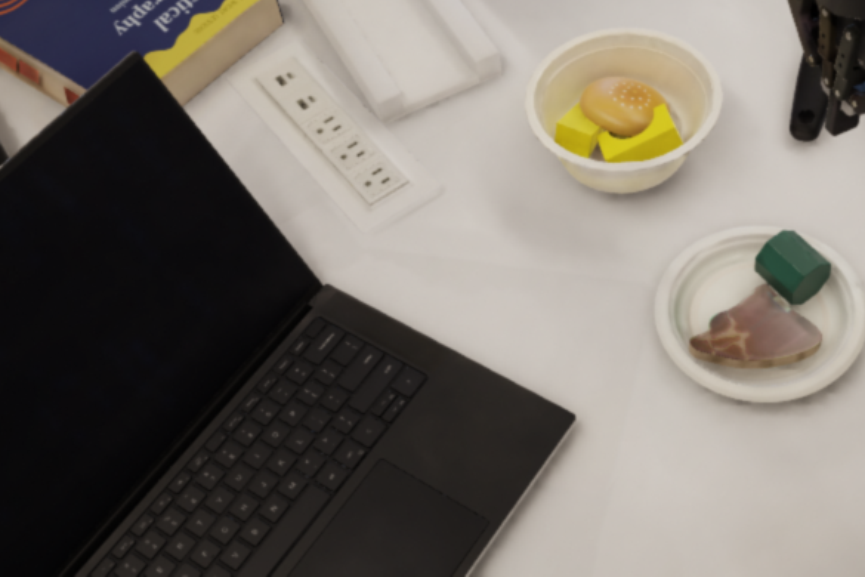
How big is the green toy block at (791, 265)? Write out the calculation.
Physical size ≈ 5.4 cm
Edge pixels: (766, 242), (818, 291)
Apparent size = √((818 − 766)² + (291 − 242)²) = 71 px
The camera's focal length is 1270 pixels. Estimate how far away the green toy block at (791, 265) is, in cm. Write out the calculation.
Distance from the camera = focal length × physical size ÷ apparent size = 1270 × 5.4 ÷ 71 = 96.6 cm
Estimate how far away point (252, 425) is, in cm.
88.4
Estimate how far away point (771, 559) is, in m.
0.81
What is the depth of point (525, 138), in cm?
105.4
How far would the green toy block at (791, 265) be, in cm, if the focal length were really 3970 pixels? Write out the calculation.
Distance from the camera = focal length × physical size ÷ apparent size = 3970 × 5.4 ÷ 71 = 301.9 cm
